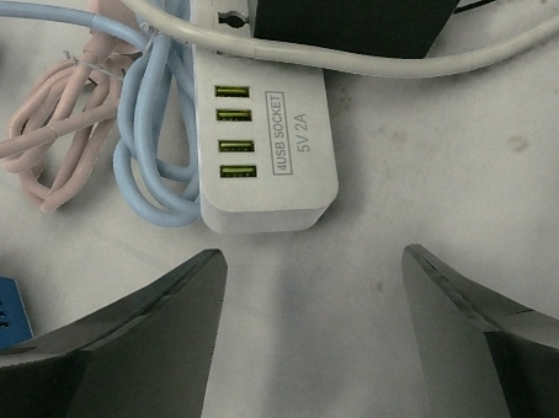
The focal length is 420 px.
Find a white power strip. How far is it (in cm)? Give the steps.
Pixel: (244, 183)
Edges: (197, 140), (331, 133)
Apparent span = √((331 − 197)² + (140 − 133)²) = 134 px
Real span ≈ 4.9 cm
Distance = focal length × real span ÷ apparent span = 420 × 4.9 ÷ 134 = 15.4 cm
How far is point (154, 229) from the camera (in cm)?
21.8
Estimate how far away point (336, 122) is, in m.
0.19
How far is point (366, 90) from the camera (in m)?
0.19
